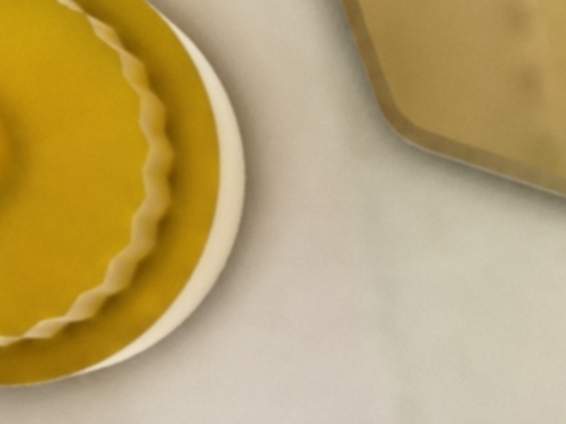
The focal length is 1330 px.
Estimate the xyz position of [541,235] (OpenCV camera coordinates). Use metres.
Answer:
(0.035, 0.003, 0.178)

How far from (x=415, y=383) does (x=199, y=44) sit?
5.4 centimetres

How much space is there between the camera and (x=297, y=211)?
182mm

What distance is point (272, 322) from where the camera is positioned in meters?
0.182

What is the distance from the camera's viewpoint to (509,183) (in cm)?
17.9

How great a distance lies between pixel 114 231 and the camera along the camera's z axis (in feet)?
0.494

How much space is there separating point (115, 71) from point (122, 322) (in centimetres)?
3.1

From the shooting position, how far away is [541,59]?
172 mm

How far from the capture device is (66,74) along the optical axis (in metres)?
0.151

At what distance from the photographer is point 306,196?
18.2 cm

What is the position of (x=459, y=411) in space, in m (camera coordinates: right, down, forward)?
(0.024, 0.027, 0.178)

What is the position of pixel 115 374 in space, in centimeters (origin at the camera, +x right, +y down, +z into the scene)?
(-2.3, 2.2, 18.4)

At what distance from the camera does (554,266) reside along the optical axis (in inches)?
6.99

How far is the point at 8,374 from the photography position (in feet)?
0.541

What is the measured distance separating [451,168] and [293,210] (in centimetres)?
2.2

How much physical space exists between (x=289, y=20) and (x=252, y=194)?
24mm
